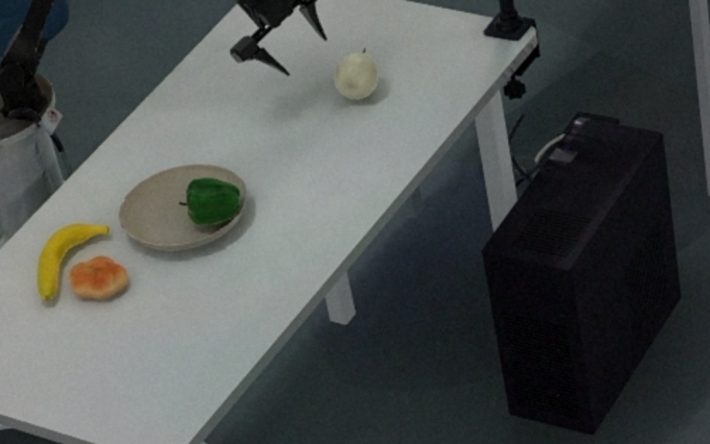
Find the distance between the pale yellow pear located at x=362, y=76 and the camera.
Answer:
14.7ft.
So is the yellow banana located at x=47, y=261 further from the camera than 11ft, would you say? Return a boolean.
Answer:
True
What's the camera depth reading for the green pepper located at x=225, y=199?
Answer:
14.1ft.
